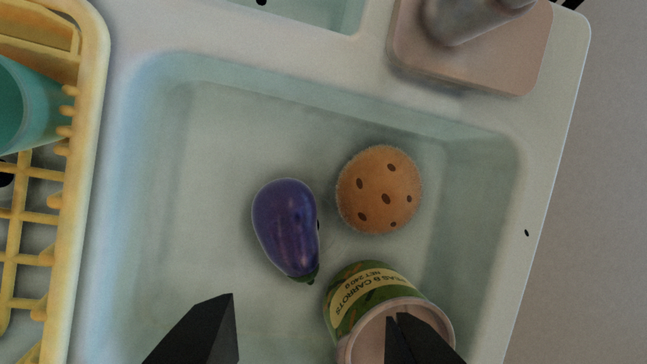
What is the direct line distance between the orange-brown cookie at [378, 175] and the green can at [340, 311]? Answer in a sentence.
Measured point to point, the orange-brown cookie at [378, 175] and the green can at [340, 311] are 0.084 m apart.
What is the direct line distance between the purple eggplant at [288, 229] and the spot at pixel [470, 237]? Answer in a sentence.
Measured point to point, the purple eggplant at [288, 229] and the spot at pixel [470, 237] are 0.118 m apart.
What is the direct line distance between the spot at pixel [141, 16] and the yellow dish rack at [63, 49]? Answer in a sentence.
Measured point to point, the spot at pixel [141, 16] and the yellow dish rack at [63, 49] are 0.054 m apart.
